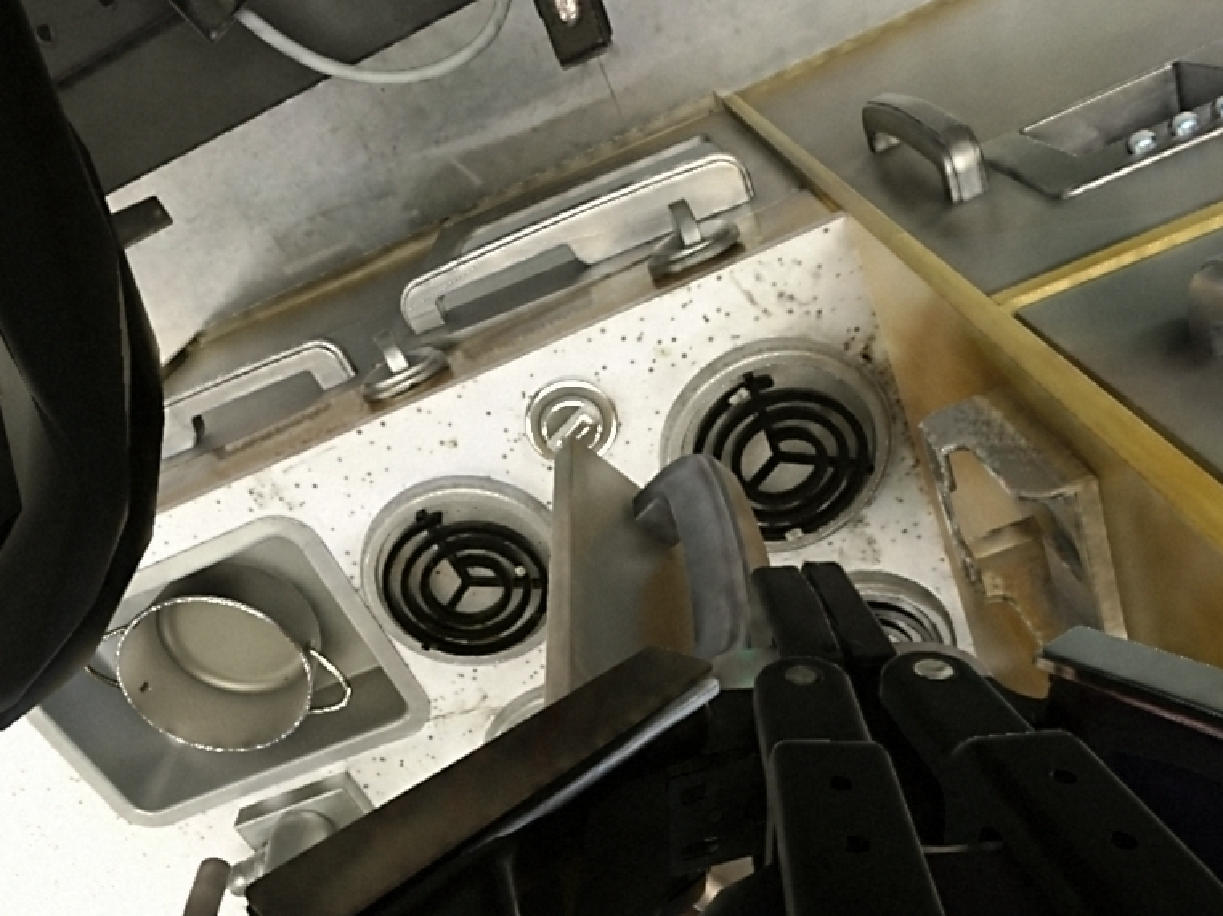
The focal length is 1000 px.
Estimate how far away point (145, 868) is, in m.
0.756
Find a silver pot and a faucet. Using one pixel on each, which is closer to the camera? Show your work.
Silver pot: at (195, 637), depth ≈ 72.7 cm
Faucet: at (203, 900), depth ≈ 55.7 cm
Compare the depths: 55.7 < 72.7
Closer to the camera: faucet
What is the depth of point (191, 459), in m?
0.700
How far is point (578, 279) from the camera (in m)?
0.644
